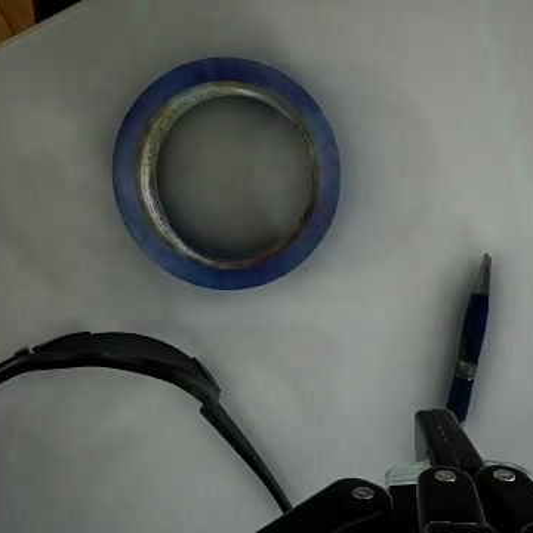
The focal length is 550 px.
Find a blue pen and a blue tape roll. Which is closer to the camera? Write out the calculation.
Blue pen: at (474, 320), depth: about 25.6 cm
Blue tape roll: at (131, 190), depth: about 23.0 cm
Compare the depths: 23.0 < 25.6
Closer: blue tape roll
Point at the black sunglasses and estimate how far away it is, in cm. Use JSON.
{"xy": [105, 347], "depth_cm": 23.3}
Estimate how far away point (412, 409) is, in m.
0.275
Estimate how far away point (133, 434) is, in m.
0.275
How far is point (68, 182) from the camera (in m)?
0.253
